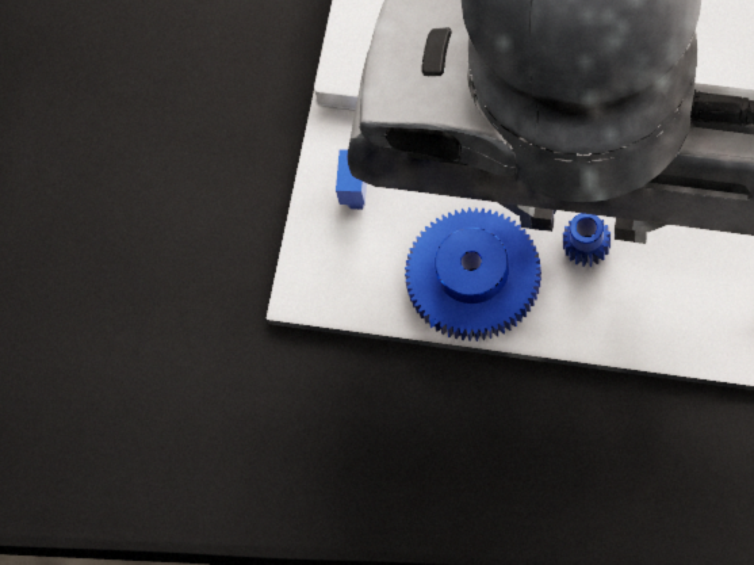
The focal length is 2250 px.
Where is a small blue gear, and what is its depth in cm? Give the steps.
Pixel: (573, 237)
Endpoints: (563, 239), (610, 239)
Size in pixels = 610 - 563 = 47 px
Physical size ≈ 2.2 cm
Depth = focal length × physical size / size in pixels = 2250 × 2.2 / 47 = 105.3 cm
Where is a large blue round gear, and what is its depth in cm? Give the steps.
Pixel: (490, 245)
Endpoints: (406, 287), (539, 261)
Size in pixels = √((539 - 406)² + (287 - 261)²) = 136 px
Physical size ≈ 6.2 cm
Depth = focal length × physical size / size in pixels = 2250 × 6.2 / 136 = 102.6 cm
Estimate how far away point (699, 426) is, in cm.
100.9
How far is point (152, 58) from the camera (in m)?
1.10
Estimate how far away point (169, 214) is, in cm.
107.1
